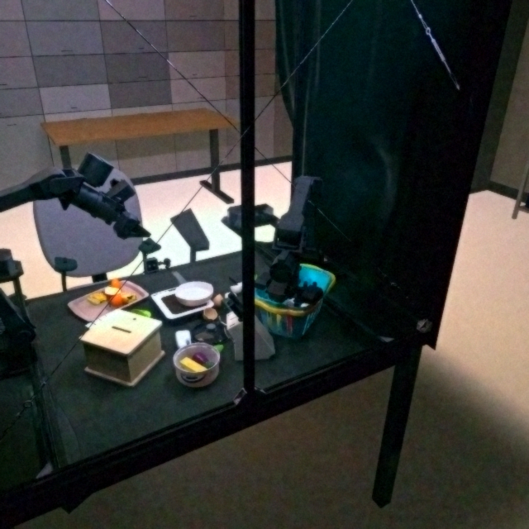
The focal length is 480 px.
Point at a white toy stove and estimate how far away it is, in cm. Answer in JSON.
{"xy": [165, 300], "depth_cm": 149.5}
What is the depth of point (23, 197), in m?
1.075
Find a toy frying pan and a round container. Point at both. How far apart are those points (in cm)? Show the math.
Toy frying pan: at (188, 293), depth ≈ 152.6 cm
Round container: at (192, 382), depth ≈ 115.7 cm
Gap across the image ≈ 20.3 cm
Depth gap = 152.6 - 115.7 = 36.9 cm
Straight-line distance = sqrt(gap across the image^2 + depth gap^2) = sqrt(20.3^2 + 36.9^2) = 42.1 cm
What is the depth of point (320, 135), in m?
1.681
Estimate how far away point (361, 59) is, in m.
1.452
